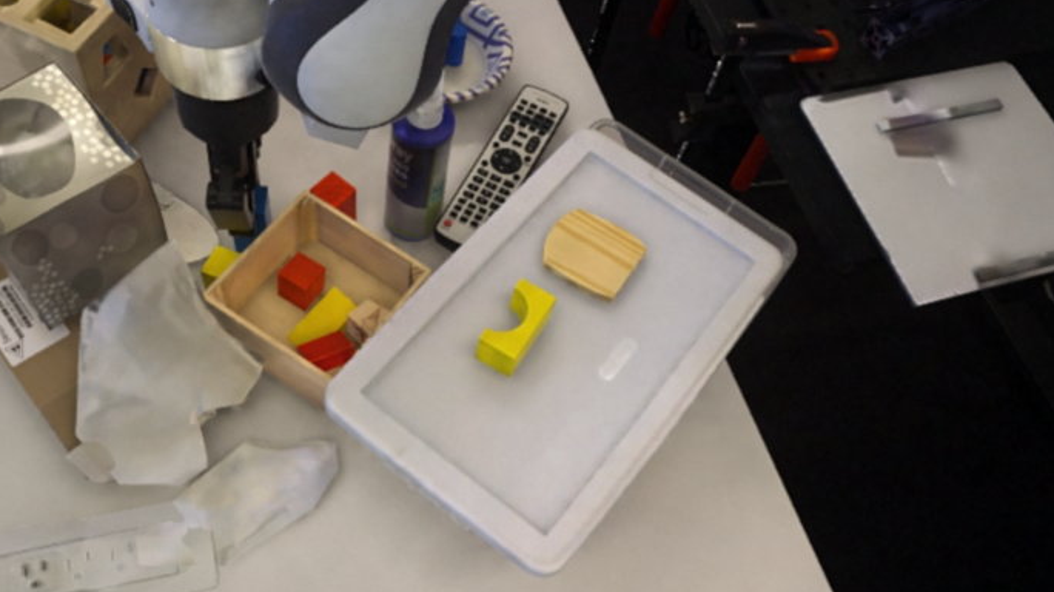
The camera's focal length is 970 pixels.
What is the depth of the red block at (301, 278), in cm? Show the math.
True size ≈ 4.1 cm
Opposite edges: (288, 301), (313, 260)
Size in pixels = sqrt((313 - 288)^2 + (301 - 260)^2) = 48 px
Distance from the camera = focal length * true size / size in pixels = 970 * 4.1 / 48 = 82.9 cm
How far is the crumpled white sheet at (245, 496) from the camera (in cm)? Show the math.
True size ≈ 16.6 cm
Opposite edges: (140, 565), (329, 442)
Size in pixels = sqrt((329 - 140)^2 + (565 - 442)^2) = 225 px
Distance from the camera = focal length * true size / size in pixels = 970 * 16.6 / 225 = 71.6 cm
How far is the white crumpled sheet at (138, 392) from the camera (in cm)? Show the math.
True size ≈ 13.6 cm
Opposite edges: (80, 440), (222, 325)
Size in pixels = sqrt((222 - 80)^2 + (440 - 325)^2) = 183 px
Distance from the camera = focal length * true size / size in pixels = 970 * 13.6 / 183 = 72.1 cm
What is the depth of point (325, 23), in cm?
50.4
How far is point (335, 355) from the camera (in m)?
0.774
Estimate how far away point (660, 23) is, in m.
1.046
